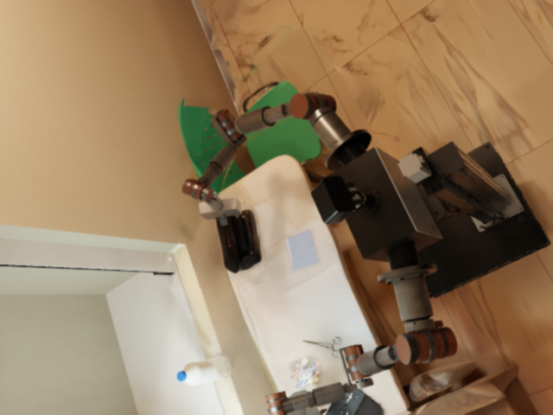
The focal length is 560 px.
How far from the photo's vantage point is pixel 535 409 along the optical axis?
7.831 ft

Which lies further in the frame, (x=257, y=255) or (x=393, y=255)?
(x=257, y=255)

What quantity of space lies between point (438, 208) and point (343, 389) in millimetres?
674

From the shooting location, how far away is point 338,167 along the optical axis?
73.64 inches

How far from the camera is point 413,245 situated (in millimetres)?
1664

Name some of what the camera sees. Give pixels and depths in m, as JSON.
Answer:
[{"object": "white bottle", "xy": [219, 367], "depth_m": 1.997}, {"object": "blue cloth", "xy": [301, 246], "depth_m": 2.271}]

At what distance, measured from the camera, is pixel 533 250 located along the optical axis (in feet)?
7.37

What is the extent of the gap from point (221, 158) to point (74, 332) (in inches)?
35.60

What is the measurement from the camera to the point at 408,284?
1.62 m

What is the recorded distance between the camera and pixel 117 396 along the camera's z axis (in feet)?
7.25

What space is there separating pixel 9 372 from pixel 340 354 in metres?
1.12

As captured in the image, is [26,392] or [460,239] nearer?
[26,392]

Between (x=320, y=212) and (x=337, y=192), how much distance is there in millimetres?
71

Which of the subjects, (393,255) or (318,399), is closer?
(393,255)

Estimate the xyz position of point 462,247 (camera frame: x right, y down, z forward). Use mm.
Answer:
(764, 165, 2302)

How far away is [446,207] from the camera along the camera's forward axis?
1760 mm

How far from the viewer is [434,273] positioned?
7.705 ft

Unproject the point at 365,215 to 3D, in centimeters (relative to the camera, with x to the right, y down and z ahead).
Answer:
(26.5, 2.4, 166.1)
